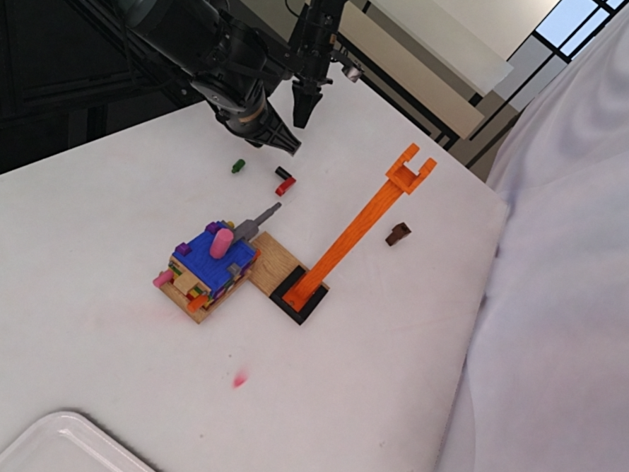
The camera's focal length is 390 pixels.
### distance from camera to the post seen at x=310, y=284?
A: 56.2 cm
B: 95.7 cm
A

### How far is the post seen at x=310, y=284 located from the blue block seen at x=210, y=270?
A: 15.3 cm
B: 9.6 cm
A

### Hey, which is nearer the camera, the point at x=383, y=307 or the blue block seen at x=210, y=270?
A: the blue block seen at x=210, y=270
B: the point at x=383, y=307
A

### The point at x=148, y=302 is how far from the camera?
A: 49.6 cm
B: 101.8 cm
A

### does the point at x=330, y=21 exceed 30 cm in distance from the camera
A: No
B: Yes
B

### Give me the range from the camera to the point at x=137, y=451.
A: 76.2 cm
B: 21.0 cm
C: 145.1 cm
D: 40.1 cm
D

